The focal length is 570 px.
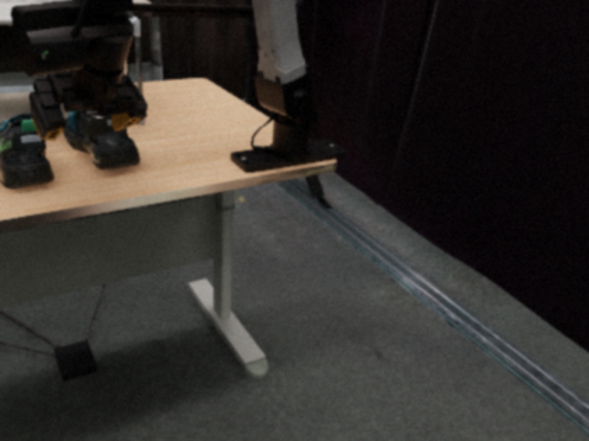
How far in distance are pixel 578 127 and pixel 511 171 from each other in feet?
0.834

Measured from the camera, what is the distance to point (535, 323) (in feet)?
5.539

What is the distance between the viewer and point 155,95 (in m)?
1.269

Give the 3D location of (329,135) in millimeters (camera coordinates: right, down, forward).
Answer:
(159, -391, 2627)

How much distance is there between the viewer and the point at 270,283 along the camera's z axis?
177.3 centimetres

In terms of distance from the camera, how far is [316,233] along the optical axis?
208.8 cm

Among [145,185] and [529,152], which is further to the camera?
[529,152]

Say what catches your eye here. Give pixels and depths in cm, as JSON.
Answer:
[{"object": "black sandal", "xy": [18, 141], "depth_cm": 79.9}]

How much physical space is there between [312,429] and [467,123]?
1.141 meters

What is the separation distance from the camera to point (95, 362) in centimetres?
136.2

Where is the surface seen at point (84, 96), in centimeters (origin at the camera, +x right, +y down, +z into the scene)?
(-26.7, -15.7, 72.1)

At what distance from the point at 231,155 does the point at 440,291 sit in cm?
103.7

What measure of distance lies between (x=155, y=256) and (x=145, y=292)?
13.44 inches

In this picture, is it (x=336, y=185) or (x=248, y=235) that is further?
(x=336, y=185)

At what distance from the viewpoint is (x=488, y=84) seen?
5.931 feet

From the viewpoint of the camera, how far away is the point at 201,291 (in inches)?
64.52

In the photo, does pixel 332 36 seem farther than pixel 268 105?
Yes

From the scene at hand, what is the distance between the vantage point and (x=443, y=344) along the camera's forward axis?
1.568 metres
